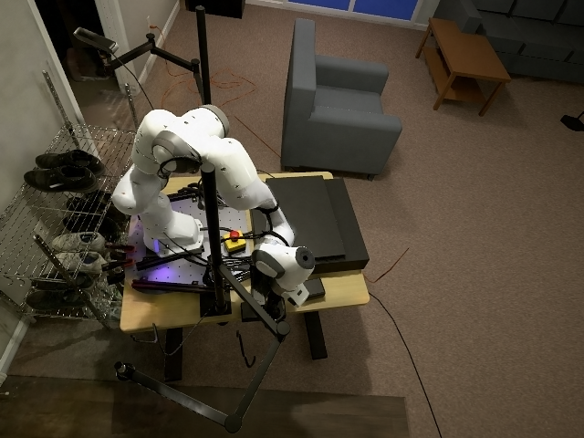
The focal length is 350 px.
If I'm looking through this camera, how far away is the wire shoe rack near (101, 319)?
1.76 m.
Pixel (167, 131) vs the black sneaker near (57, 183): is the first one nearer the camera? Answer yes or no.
yes
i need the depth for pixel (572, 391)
Somewhere near 2.01 m.
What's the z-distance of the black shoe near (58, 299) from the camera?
1.71 m, roughly.
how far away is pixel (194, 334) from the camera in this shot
1.92 m or so.
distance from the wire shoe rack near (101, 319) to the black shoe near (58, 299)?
Estimated: 0.22 m.
